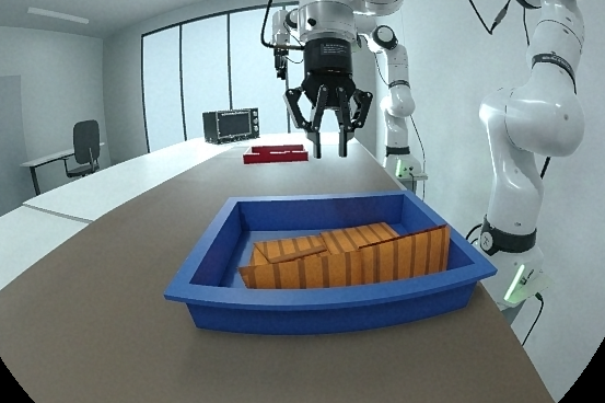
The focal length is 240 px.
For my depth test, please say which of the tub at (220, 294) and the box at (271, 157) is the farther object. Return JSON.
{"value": "box"}
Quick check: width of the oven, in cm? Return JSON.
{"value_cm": 23.2}
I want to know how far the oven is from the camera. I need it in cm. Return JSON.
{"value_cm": 174.0}
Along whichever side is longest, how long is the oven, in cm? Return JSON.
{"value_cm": 42.5}
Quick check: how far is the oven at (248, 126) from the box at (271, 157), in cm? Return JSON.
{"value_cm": 79.6}
